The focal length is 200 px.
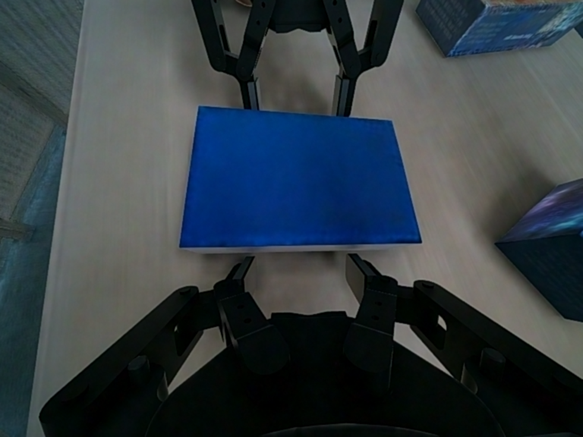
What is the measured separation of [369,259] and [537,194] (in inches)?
8.31

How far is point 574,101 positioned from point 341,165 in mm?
386

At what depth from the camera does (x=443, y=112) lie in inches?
9.20

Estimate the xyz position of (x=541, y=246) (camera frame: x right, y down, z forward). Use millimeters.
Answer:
(197, 22, 157)

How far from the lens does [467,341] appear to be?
2.76 inches

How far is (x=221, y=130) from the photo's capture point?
14.3 cm

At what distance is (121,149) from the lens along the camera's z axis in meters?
0.17

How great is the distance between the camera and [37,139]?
0.81 m

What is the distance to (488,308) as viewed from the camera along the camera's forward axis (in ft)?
0.56

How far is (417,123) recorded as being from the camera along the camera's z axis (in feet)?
0.73

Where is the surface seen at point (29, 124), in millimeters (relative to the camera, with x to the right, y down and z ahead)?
(-1030, -369, 781)

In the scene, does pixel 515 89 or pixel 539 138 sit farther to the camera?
pixel 515 89

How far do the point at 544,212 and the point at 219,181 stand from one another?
0.29m

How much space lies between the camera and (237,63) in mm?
147

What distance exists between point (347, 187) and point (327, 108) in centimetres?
12.3

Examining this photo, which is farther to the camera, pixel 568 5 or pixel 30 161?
pixel 30 161

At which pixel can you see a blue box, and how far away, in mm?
[254, 177], 135 mm

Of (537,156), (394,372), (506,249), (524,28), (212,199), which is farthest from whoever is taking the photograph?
(524,28)
